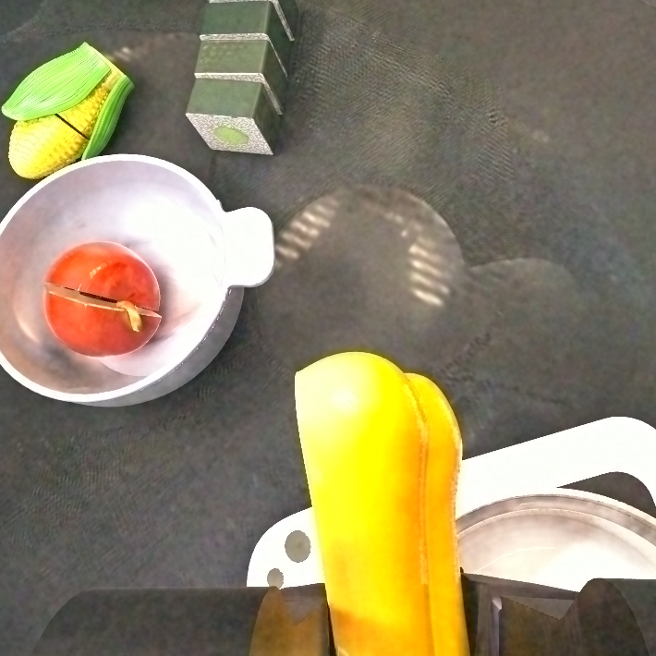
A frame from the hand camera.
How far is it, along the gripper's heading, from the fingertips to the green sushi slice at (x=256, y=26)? 21.2 cm
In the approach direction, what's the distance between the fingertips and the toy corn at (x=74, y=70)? 22.0 cm
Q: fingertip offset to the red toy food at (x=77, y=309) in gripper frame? left: 13.1 cm, up: 7.5 cm and forward: 17.7 cm
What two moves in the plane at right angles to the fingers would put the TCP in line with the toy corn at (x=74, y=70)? left: 15.5 cm and up: 20.3 cm
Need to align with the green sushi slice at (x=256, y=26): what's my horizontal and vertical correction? left: 6.0 cm and up: 22.3 cm
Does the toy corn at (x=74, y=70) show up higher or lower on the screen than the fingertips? higher
